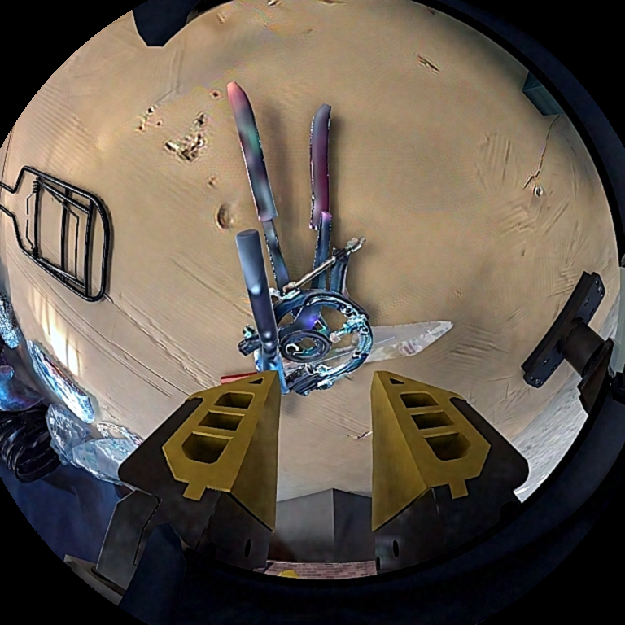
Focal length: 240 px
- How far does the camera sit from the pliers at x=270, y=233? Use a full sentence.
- The pliers at x=270, y=233 is at a depth of 17.3 cm.
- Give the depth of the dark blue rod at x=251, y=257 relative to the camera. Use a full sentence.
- The camera is separated from the dark blue rod at x=251, y=257 by 15.0 cm.
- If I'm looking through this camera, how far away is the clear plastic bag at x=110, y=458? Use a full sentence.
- The clear plastic bag at x=110, y=458 lies at roughly 40.5 cm from the camera.
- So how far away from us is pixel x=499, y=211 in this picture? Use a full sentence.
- From the lens, pixel x=499, y=211 is about 16.9 cm away.
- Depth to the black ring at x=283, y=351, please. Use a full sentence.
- Along the camera's viewing axis, the black ring at x=283, y=351 is 21.6 cm out.
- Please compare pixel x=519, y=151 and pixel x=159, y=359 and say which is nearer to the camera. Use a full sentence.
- Depth-wise, of pixel x=519, y=151 and pixel x=159, y=359, the nearer is pixel x=519, y=151.
